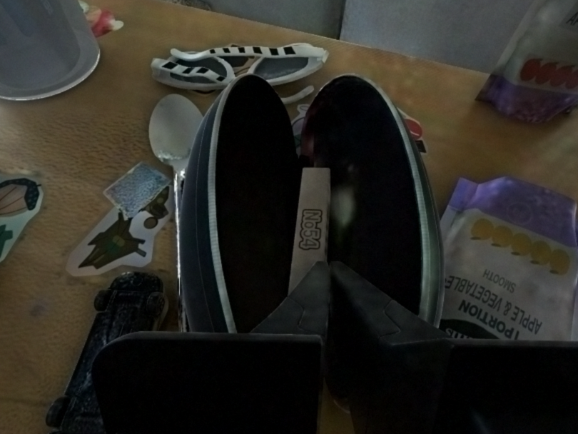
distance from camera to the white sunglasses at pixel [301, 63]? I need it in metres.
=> 0.22m
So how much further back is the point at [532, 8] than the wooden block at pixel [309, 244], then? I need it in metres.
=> 0.03m
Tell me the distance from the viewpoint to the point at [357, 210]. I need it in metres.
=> 0.16m
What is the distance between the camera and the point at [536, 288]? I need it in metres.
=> 0.13m
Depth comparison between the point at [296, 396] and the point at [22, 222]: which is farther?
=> The point at [22, 222]
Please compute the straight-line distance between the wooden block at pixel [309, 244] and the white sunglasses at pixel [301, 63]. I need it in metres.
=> 0.15m
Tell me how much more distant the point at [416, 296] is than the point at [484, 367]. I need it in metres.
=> 0.09m
